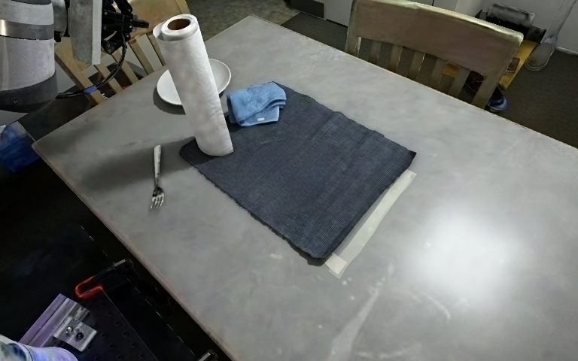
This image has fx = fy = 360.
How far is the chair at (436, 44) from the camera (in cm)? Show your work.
Real size ≈ 42.0 cm
Endpoints: (351, 9), (504, 72)
Size in the image = √((504 - 351)² + (72 - 9)²) = 165 px
Depth = focal length · real size / size in the image = 360 · 42.0 / 165 = 91.6 cm
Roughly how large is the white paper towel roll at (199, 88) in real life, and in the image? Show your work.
Real size ≈ 28.6 cm
Endpoints: (171, 18), (226, 154)
Size in the image = √((226 - 171)² + (154 - 18)²) = 147 px
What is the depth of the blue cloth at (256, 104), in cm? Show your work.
Real size ≈ 14.3 cm
Endpoints: (228, 109), (286, 99)
Size in the image = √((286 - 228)² + (109 - 99)²) = 59 px
Depth = focal length · real size / size in the image = 360 · 14.3 / 59 = 87.3 cm
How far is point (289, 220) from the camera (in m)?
0.69
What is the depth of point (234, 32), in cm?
113.2
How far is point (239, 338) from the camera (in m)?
0.57
